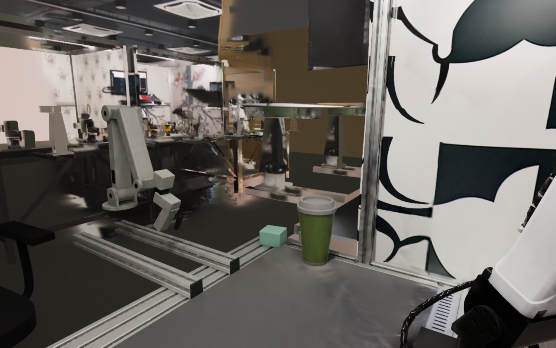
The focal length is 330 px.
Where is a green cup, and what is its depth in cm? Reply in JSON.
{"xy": [315, 207], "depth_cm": 71.2}
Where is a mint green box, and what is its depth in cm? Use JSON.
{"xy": [273, 233], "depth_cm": 85.5}
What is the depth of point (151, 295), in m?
0.639
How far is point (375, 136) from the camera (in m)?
0.712
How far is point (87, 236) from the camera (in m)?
0.853
